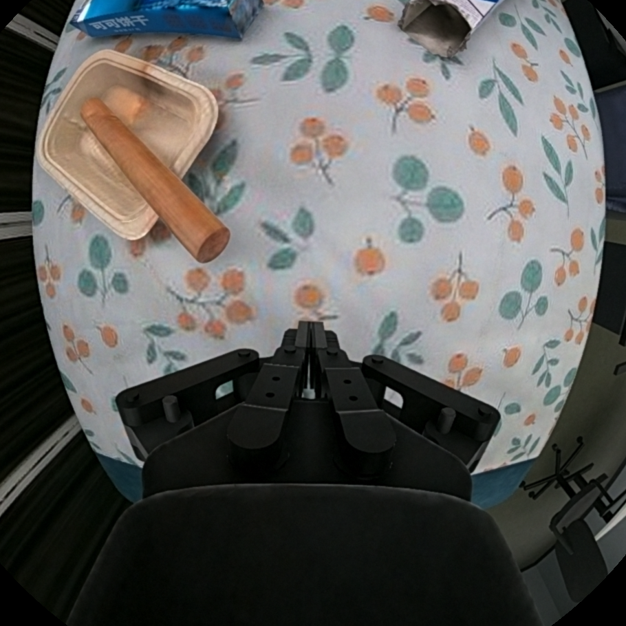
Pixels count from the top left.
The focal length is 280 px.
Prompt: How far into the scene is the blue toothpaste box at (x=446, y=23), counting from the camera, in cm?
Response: 14.2 centimeters.

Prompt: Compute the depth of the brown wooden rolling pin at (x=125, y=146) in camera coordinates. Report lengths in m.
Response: 0.138 meters.

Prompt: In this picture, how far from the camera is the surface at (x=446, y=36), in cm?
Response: 14.9 centimeters.

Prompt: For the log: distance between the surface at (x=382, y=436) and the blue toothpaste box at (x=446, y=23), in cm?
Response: 33.5 centimeters.

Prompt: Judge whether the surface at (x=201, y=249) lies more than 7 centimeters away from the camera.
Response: Yes.

